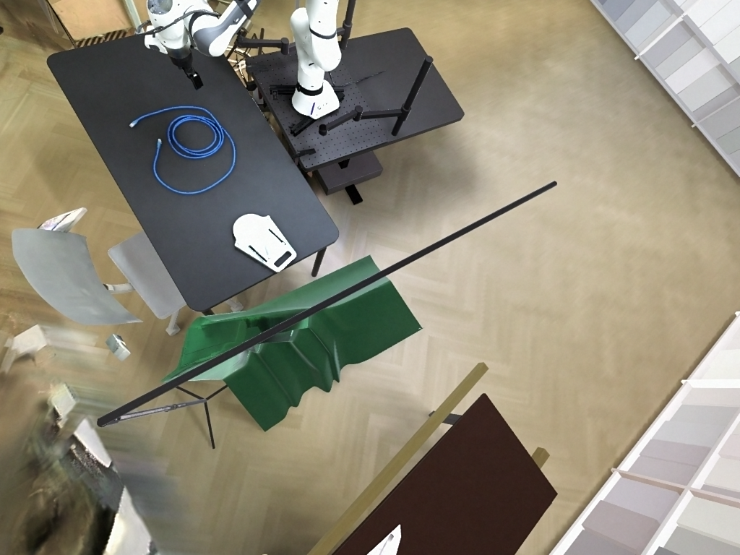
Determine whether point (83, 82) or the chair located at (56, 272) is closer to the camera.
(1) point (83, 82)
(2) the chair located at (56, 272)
2
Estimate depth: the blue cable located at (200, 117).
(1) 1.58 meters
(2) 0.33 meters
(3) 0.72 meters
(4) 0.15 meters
1
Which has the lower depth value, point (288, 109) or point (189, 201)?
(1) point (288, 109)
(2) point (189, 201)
2
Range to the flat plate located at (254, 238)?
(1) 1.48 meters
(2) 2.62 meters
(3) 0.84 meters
1
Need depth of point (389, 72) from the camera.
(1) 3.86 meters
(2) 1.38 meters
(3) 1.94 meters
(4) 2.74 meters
3
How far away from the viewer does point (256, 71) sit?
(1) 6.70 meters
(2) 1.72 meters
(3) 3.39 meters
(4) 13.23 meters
2
